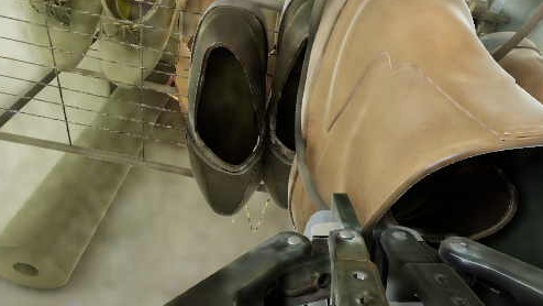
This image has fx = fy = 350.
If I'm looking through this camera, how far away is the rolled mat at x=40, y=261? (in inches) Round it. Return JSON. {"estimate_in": 22}
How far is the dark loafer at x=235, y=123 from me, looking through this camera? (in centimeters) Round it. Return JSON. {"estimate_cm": 43}
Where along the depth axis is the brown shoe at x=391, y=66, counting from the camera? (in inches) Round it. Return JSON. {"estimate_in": 6}
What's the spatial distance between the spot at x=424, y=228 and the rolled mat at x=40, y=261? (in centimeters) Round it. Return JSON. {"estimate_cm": 58}
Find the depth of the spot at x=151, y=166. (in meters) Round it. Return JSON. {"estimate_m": 0.53}
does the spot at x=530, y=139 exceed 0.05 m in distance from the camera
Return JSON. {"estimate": true}
